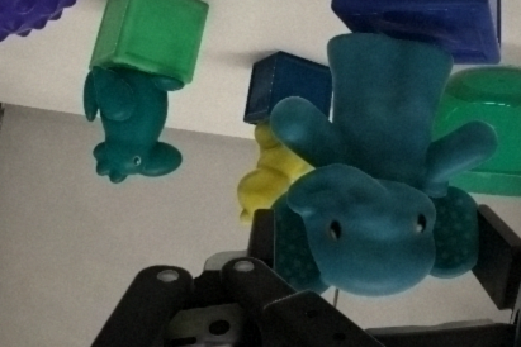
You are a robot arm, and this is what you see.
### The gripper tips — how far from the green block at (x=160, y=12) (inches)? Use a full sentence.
The green block at (x=160, y=12) sits 7.3 in from the gripper's fingertips.

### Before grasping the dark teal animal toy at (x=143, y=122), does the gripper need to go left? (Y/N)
Y

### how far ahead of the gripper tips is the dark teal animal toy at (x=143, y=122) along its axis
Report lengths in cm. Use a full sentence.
Depth-wise, along the approach, the dark teal animal toy at (x=143, y=122) lies in front of the fingers by 11.7 cm.

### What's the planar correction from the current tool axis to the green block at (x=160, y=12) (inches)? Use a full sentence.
The in-plane displacement from the gripper axis to the green block at (x=160, y=12) amounts to 4.1 in left and 3.0 in up.

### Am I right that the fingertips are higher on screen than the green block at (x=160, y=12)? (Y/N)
N.

